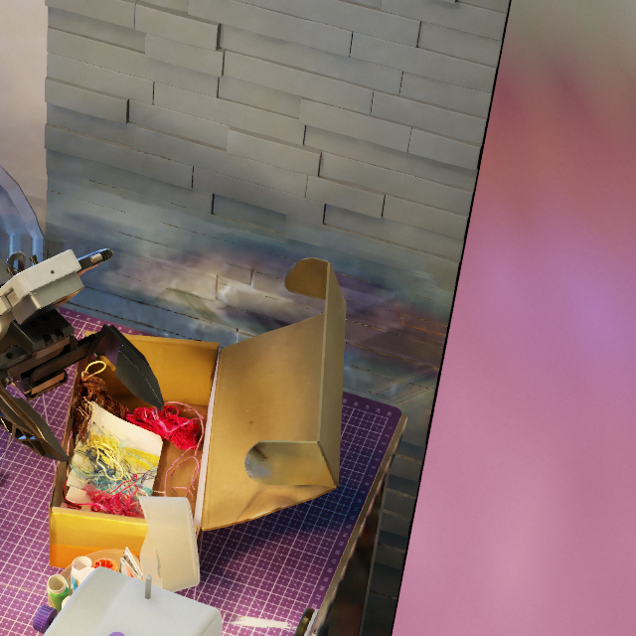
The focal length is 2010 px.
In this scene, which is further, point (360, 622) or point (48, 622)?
point (360, 622)

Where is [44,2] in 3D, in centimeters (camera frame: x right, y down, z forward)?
(-23.6, -27.2, 173.1)

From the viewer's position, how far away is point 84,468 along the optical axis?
1593 millimetres

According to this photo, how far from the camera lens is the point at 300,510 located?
1.621m

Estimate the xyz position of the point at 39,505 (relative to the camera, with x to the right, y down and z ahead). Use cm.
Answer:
(-22.2, 14.9, 159.9)

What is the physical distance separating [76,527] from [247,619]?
0.149 metres

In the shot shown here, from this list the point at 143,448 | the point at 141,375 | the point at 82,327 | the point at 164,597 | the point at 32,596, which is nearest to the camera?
the point at 164,597

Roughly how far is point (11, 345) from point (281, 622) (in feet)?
1.018

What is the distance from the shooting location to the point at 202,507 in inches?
60.28

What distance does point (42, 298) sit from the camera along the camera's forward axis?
1.370 m

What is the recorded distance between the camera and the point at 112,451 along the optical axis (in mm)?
1599

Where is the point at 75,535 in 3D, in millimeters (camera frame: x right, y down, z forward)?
(-184, 165, 1524)

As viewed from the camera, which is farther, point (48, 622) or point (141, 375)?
point (141, 375)

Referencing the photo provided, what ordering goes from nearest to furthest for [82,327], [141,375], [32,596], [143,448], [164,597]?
[164,597] < [141,375] < [32,596] < [143,448] < [82,327]

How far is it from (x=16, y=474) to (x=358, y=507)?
0.911ft

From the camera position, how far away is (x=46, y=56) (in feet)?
5.802

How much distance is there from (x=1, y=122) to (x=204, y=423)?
0.366m

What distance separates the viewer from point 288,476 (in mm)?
1472

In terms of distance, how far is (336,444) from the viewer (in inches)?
58.88

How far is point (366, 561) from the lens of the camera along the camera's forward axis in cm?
180.8

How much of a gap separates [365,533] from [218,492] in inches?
11.12

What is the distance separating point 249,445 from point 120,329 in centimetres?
25.4

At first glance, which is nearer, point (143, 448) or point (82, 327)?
point (143, 448)
